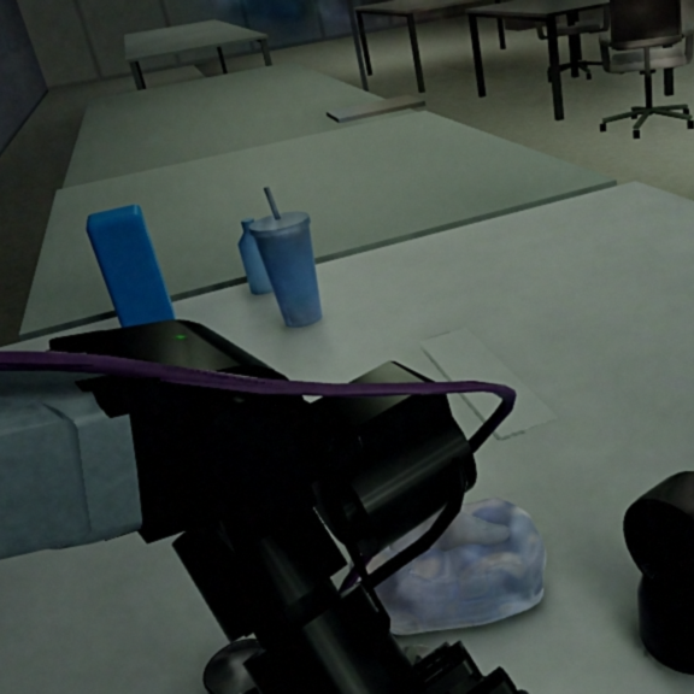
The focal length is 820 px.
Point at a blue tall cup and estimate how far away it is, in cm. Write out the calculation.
Location: (286, 241)
Edge pixels: (278, 209), (292, 327)
Span in the image = sqrt((292 - 278)**2 + (327 - 209)**2) = 119 px
Actual span ~ 18.2 cm
Depth = focal length * actual span / span in the image = 820 * 18.2 / 119 = 125.4 cm
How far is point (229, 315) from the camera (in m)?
1.36
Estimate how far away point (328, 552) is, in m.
0.34
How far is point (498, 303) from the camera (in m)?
1.26
